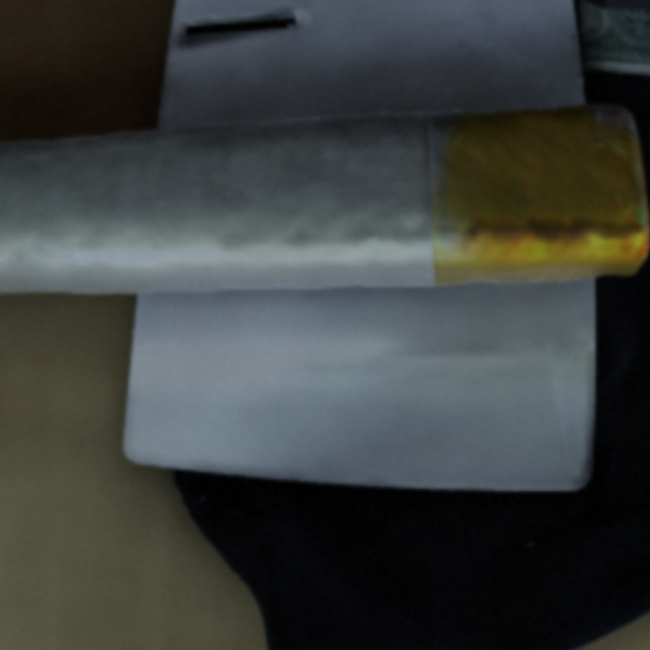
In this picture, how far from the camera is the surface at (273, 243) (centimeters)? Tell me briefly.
The depth is 25.5cm.

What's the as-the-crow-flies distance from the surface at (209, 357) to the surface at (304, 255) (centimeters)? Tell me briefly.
Approximately 8.1cm.

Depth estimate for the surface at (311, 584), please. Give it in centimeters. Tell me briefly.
26.8cm.

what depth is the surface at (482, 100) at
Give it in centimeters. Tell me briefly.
30.8cm, roughly.

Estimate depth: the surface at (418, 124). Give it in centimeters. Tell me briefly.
Somewhere near 25.1cm.

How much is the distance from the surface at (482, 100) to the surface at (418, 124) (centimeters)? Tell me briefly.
It comes to 7.3cm.

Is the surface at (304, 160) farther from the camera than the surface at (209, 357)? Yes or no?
No.

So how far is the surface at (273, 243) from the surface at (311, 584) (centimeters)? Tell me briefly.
Best guess: 13.0cm.

